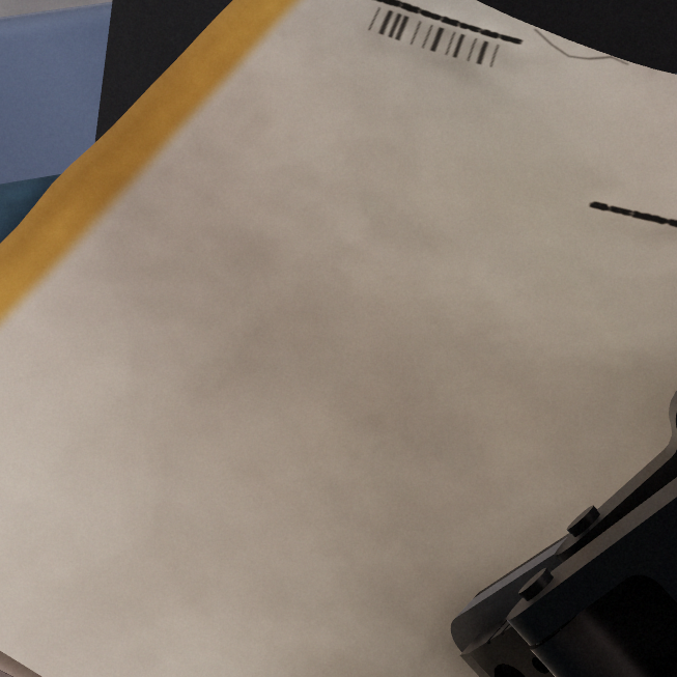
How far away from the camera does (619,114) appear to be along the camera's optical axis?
1.672 ft

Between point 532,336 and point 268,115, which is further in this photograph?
point 268,115

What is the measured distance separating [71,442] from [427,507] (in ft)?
0.19

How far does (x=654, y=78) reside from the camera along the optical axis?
520 millimetres

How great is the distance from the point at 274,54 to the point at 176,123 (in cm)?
3.2

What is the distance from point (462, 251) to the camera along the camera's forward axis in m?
0.47

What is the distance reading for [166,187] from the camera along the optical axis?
469 millimetres

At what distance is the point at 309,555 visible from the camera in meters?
0.41

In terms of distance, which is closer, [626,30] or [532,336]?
[532,336]

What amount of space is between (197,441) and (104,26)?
839 millimetres

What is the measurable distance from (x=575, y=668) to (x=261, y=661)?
0.07 meters

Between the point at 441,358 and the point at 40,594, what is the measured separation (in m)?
0.09

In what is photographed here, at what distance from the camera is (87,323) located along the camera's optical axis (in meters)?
0.44

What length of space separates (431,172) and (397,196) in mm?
11

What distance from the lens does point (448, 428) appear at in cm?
43.6

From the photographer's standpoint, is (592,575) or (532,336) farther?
(532,336)

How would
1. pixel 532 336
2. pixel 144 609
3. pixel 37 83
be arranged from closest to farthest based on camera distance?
pixel 144 609 → pixel 532 336 → pixel 37 83

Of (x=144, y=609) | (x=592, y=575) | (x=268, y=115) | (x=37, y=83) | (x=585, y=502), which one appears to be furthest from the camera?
(x=37, y=83)

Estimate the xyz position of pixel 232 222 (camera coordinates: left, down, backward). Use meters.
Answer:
(0.019, -0.021, -0.465)

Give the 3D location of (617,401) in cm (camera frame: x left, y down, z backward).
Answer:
(-4.8, 1.1, -44.7)

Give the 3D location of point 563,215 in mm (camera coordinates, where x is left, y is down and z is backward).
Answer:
(-42, -23, -483)

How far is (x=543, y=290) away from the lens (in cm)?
46.6

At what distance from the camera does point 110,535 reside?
404mm
